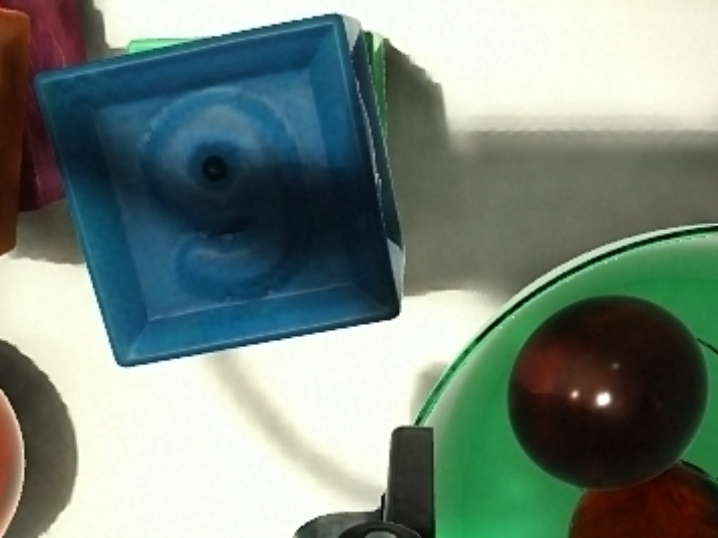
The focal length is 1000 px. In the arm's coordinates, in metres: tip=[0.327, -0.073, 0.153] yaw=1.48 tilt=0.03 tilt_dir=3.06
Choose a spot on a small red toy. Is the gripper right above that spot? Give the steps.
Small red toy: at (630, 532)
Where the gripper would land: (528, 314)
Error right in the image: about 0.029 m
Error up in the image: about -0.055 m
Image right, in the arm's axes = (cos(yaw), sin(yaw)) = (cos(1.48), sin(1.48)) = (0.091, 0.996)
Image up, in the arm's axes = (-sin(yaw), cos(yaw)) = (-0.996, 0.091)
Move = error right * image right + error up * image up = 0.029 * (0.091, 0.996) + (-0.055) * (-0.996, 0.091) = (0.057, 0.024) m
Goal = tip + move = (0.327, -0.073) + (0.057, 0.024) = (0.384, -0.049) m
Distance to move = sqrt(0.057^2 + 0.024^2) = 0.062 m
Lined up (within 0.02 m)? 0.062 >= 0.02, so no
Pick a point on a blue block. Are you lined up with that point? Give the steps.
Blue block: at (178, 168)
Where the gripper would land: (528, 314)
Error right in the image: about -0.074 m
Error up in the image: about 0.045 m
Image right, in the arm's axes = (cos(yaw), sin(yaw)) = (cos(1.48), sin(1.48)) = (0.091, 0.996)
Image up, in the arm's axes = (-sin(yaw), cos(yaw)) = (-0.996, 0.091)
Move = error right * image right + error up * image up = -0.074 * (0.091, 0.996) + 0.045 * (-0.996, 0.091) = (-0.052, -0.070) m
Goal = tip + move = (0.327, -0.073) + (-0.052, -0.070) = (0.275, -0.143) m
Distance to move = sqrt((-0.052)^2 + (-0.070)^2) = 0.087 m
Lined up (within 0.02 m)? 0.087 >= 0.02, so no
